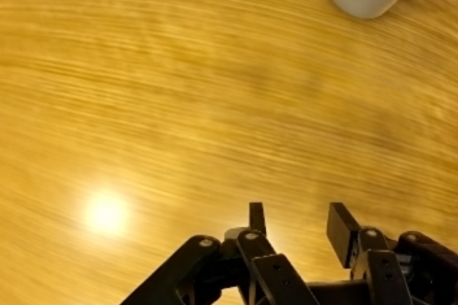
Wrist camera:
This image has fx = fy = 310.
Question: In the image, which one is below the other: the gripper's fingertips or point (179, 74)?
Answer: the gripper's fingertips

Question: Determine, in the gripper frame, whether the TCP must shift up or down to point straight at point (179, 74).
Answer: up

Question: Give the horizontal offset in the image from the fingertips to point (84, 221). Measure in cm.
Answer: left: 19.8

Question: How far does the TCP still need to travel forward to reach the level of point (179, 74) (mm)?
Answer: 160

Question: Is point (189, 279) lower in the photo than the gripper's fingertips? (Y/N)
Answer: Y

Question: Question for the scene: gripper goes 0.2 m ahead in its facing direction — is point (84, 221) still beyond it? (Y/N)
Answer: N

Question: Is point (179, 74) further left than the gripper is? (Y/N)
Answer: Y

